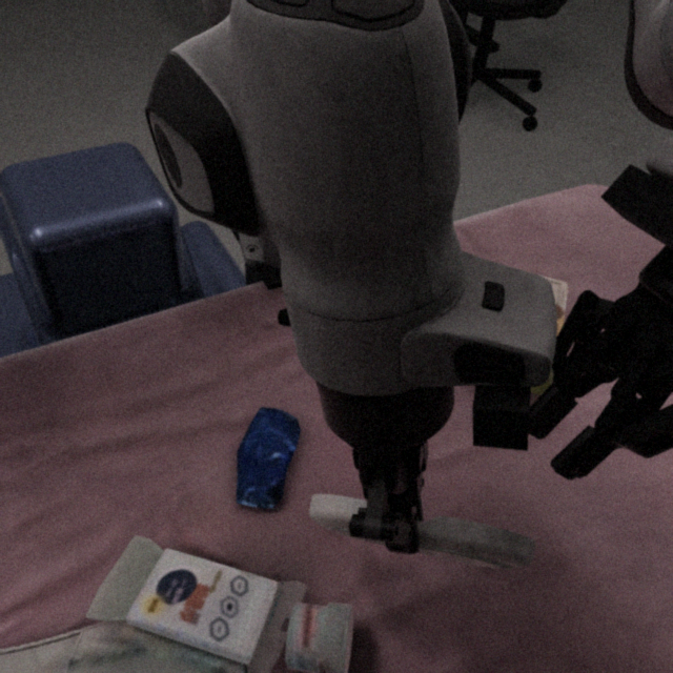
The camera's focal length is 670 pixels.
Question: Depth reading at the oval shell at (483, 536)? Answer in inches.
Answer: 17.3 inches.

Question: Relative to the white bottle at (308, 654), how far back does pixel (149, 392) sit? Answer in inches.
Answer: 8.5 inches.

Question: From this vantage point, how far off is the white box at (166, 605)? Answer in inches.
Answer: 21.4 inches.

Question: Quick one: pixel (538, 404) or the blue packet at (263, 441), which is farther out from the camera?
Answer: The blue packet at (263, 441).

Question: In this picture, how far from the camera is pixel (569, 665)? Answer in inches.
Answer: 21.6 inches.

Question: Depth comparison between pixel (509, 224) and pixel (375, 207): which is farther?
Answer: Pixel (509, 224).

